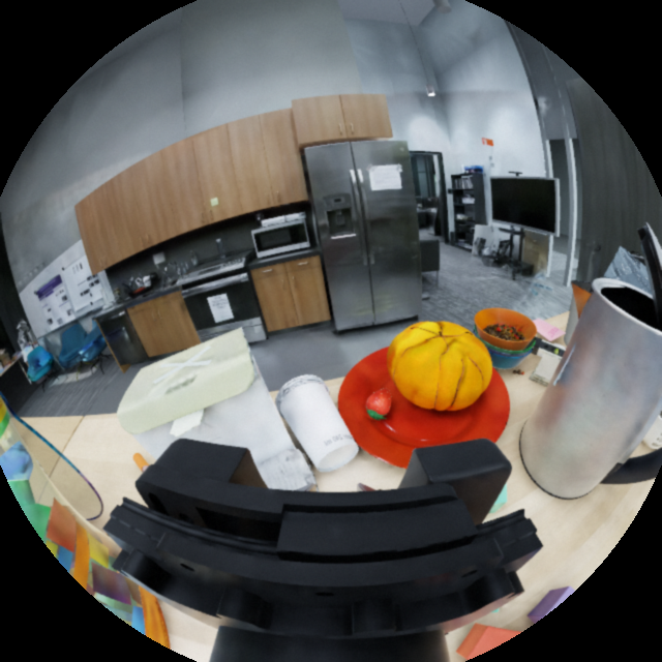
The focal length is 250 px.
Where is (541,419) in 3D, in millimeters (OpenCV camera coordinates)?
(237, 100, 193)

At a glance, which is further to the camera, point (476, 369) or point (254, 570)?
point (476, 369)

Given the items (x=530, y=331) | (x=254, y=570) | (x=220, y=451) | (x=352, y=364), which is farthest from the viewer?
(x=352, y=364)

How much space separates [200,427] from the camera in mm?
213

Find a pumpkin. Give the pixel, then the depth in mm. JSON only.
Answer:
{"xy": [447, 352], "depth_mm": 273}

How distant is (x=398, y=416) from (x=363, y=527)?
1.075 ft

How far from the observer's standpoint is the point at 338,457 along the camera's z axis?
270 millimetres

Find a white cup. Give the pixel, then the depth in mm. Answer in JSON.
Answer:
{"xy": [316, 410], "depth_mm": 286}

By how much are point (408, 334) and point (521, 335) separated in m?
0.25

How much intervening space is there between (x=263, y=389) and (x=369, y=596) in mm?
219

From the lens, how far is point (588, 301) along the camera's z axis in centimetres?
13.7

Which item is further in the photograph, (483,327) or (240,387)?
(483,327)

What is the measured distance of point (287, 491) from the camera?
3.3 centimetres

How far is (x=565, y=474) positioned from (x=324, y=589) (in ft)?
0.99

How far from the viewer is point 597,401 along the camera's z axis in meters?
0.11

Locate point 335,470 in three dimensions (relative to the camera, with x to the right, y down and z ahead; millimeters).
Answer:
(6, 174, 274)

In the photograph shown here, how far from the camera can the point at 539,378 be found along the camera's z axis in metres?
0.30

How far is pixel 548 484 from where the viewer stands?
0.16 m

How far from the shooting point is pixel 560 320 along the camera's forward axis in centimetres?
43.2

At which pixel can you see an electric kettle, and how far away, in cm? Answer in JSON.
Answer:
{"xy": [564, 443], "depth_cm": 14.7}
